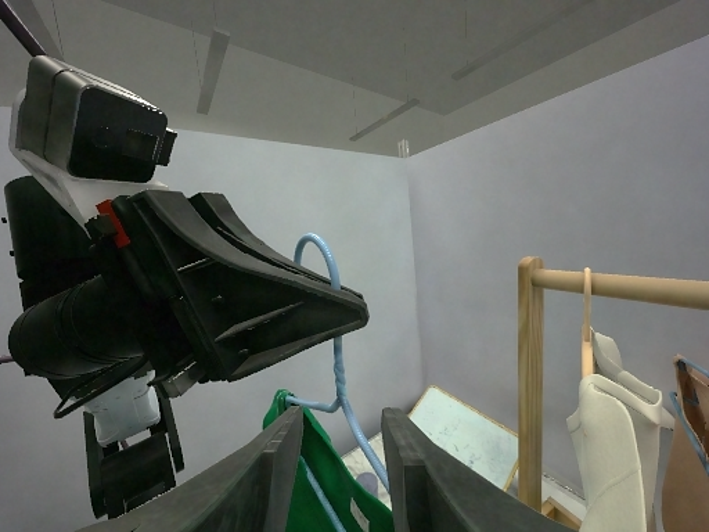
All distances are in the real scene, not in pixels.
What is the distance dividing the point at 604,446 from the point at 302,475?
0.299 metres

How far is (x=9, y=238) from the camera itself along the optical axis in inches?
17.44

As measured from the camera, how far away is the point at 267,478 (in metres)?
0.064

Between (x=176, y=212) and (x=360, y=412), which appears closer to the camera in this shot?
(x=176, y=212)

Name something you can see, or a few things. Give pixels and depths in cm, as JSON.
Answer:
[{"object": "beige hanger", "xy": [587, 345], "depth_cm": 34.8}, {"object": "wooden clothes rack", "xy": [531, 442], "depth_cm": 45.0}, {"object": "blue hanger", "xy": [339, 385], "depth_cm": 15.0}]

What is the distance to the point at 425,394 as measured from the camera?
2.759 ft

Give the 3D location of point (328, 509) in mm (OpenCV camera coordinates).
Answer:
(-21, 196, 207)

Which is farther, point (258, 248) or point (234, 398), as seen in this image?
point (234, 398)

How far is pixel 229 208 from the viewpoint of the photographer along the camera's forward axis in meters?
0.164

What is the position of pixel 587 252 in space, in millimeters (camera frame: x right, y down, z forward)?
(507, -29, 557)

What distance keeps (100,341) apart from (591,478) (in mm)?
432

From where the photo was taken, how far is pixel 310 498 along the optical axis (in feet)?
0.772

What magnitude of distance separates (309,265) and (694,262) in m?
0.779

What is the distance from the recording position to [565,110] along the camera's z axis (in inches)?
21.95

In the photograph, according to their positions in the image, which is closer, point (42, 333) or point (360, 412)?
point (42, 333)

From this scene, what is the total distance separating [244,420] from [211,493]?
2.440 ft

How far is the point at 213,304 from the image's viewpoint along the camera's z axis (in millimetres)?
136

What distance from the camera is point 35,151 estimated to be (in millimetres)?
111
